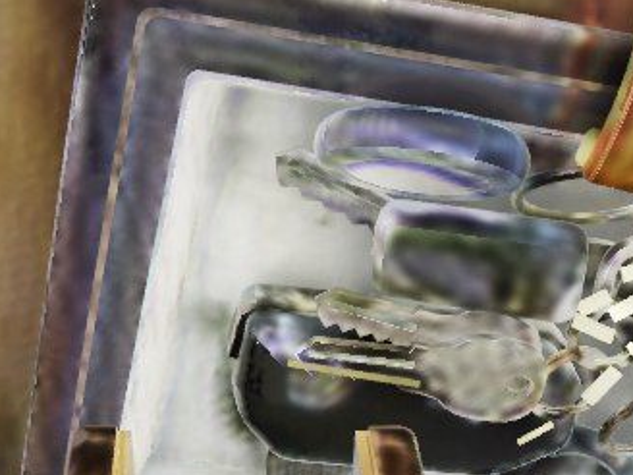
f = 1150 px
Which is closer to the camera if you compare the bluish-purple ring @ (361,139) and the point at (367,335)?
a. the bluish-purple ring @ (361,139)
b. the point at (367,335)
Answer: a.
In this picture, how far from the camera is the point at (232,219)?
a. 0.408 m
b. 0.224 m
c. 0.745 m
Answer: b.
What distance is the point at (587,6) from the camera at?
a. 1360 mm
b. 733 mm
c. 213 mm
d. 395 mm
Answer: c.
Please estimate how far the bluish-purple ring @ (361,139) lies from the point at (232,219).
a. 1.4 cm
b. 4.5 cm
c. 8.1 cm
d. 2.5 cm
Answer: b.
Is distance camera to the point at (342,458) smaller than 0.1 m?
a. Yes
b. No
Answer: b.
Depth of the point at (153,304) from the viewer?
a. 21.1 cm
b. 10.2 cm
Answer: a.
